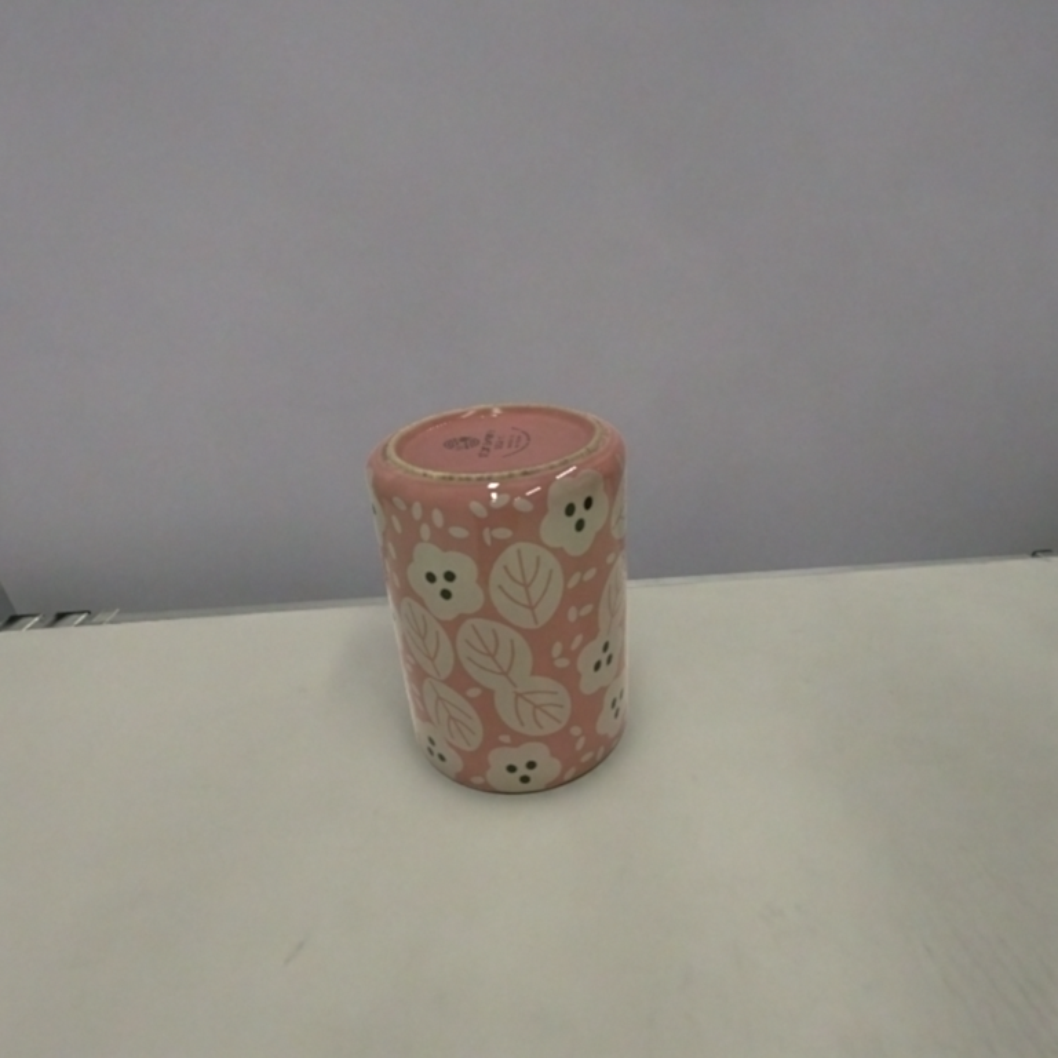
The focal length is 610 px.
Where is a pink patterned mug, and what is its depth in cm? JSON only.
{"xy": [506, 674], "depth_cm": 19.2}
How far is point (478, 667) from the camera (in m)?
0.192
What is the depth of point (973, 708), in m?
0.239
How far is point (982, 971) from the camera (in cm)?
15.8
